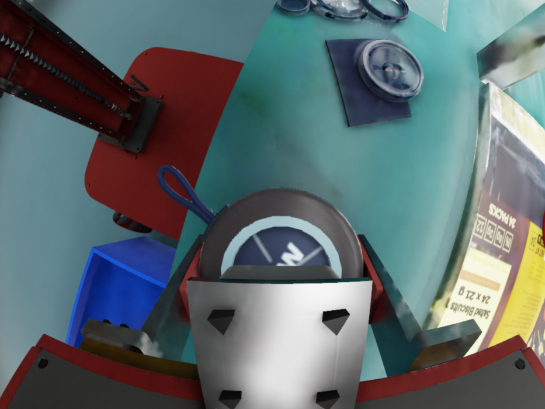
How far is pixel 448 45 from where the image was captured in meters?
0.208

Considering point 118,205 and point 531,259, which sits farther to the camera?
point 118,205

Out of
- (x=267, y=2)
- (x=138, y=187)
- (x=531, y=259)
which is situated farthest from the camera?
(x=267, y=2)

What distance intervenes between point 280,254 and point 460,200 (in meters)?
0.221

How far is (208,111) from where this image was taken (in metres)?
0.640

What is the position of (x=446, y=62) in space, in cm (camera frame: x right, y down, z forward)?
(20.3, -17.0, 20.8)

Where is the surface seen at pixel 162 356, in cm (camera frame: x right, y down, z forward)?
(-3.9, 5.2, 6.8)

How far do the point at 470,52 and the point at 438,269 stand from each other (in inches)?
11.13

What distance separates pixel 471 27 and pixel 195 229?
17.64 inches

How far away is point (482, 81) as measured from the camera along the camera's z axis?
0.672 ft

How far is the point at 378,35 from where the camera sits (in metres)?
0.210

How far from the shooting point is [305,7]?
0.203m

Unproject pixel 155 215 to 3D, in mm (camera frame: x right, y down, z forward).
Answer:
(-326, 30, 639)

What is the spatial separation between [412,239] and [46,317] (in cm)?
187.9

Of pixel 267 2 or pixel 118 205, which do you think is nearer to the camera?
pixel 118 205

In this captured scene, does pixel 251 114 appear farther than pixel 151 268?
No

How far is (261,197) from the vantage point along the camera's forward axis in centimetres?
10.1

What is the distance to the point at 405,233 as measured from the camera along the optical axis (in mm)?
207

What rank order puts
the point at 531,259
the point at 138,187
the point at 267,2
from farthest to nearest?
the point at 267,2 → the point at 138,187 → the point at 531,259

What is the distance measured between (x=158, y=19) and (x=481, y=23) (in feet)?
4.670

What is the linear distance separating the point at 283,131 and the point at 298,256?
14.0cm

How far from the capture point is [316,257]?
0.328 ft

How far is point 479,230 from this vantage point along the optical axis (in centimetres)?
18.2
